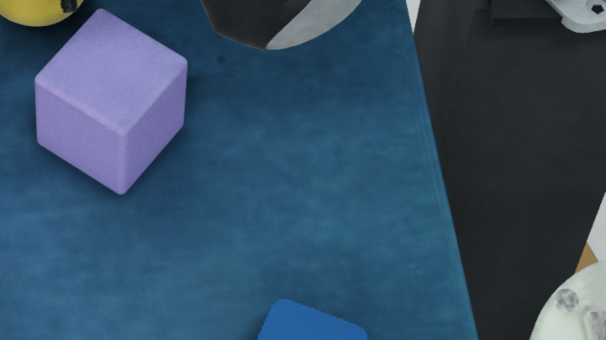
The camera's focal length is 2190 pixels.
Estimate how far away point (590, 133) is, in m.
1.64
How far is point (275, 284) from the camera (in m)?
1.38
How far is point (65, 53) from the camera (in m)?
1.37
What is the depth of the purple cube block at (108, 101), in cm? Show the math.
True size ≈ 10.0 cm
Edges: (69, 163), (150, 36)
Apparent size = √((150 - 69)² + (163 - 36)²) = 151 px
Distance = focal length × true size / apparent size = 2190 × 10.0 / 151 = 145.0 cm
